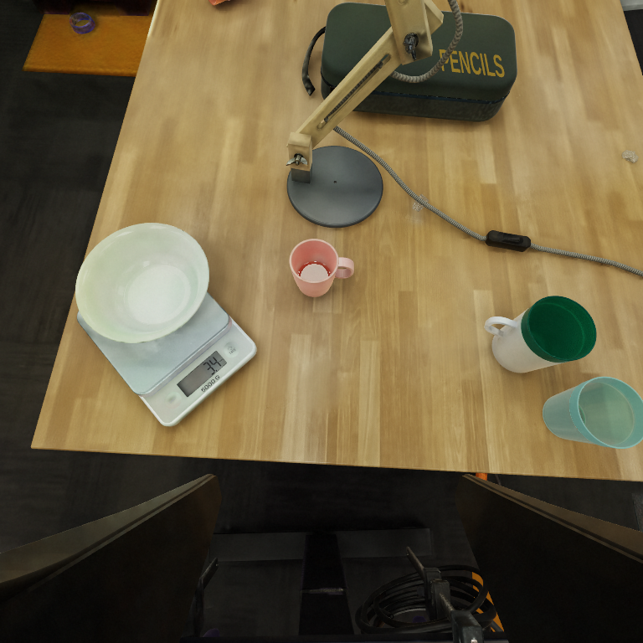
How far is it from the cord seen at [420, 201] over to the pink cup seen at [307, 263]? Tell me briefly.
Looks like 19.2 cm.
Can you tell how far the cord seen at [420, 201] is from the camera? Tell me briefly.
The cord seen at [420, 201] sits about 54.2 cm away.
Report the depth value at the turquoise cup seen at [605, 403]. Tell me briefly.
The camera is 43.8 cm from the turquoise cup seen at [605, 403].
